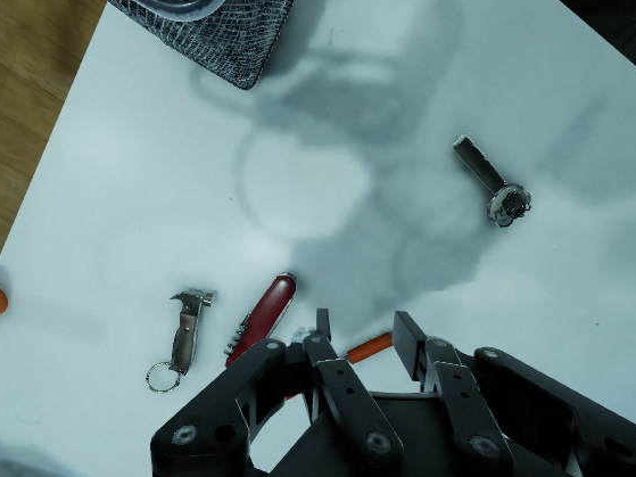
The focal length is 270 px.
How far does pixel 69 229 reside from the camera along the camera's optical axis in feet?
0.68

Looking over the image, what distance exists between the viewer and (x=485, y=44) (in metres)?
0.20

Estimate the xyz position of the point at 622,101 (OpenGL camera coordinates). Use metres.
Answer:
(0.220, 0.097, -0.204)

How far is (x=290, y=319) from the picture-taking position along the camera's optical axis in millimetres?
221

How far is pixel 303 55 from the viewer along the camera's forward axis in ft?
0.64

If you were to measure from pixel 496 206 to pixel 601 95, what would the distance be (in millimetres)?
107

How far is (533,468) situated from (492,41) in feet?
0.79

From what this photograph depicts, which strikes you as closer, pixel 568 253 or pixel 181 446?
pixel 181 446

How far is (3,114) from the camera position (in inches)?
34.38

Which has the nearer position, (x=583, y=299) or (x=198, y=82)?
(x=198, y=82)

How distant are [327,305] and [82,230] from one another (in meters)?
0.20

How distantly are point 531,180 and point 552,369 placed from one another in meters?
0.17

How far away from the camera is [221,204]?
20.7 cm

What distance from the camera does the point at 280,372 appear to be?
0.11 m

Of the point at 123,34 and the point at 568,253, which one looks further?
the point at 568,253

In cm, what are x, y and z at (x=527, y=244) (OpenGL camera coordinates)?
(16.6, -0.6, -21.7)

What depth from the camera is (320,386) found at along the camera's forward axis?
9.0 cm
